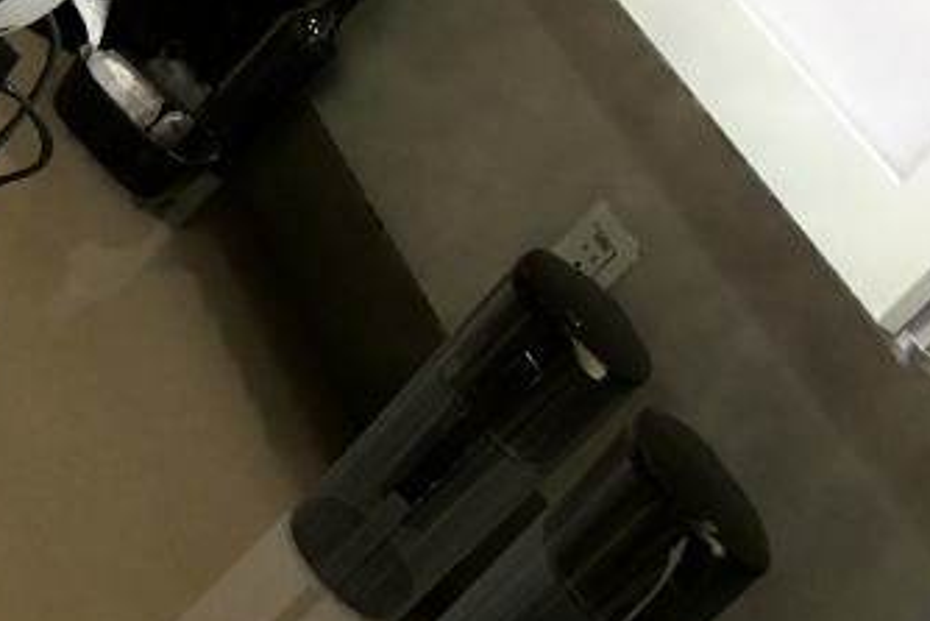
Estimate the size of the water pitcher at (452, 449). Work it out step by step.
Actual size ≈ 28.7 cm
Edge pixels: (323, 579), (609, 292)
Apparent size = √((609 − 323)² + (579 − 292)²) = 405 px
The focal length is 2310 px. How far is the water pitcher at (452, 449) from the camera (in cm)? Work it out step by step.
Distance from the camera = focal length × actual size / apparent size = 2310 × 28.7 / 405 = 163.7 cm
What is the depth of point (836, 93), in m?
1.304
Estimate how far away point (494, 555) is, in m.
1.733
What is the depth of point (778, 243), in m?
1.690
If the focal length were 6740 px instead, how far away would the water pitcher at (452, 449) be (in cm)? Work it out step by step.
Distance from the camera = focal length × actual size / apparent size = 6740 × 28.7 / 405 = 477.6 cm
